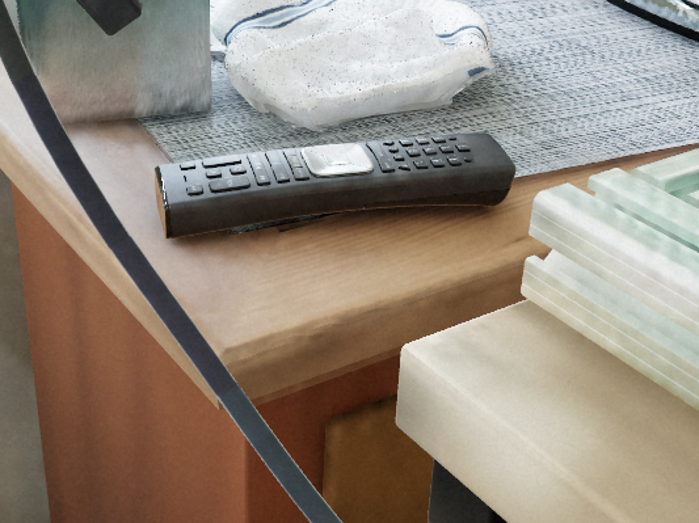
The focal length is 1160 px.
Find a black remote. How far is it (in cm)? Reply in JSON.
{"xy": [293, 188], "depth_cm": 59.3}
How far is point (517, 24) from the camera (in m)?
0.892
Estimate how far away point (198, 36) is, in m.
0.698
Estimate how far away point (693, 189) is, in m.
0.381
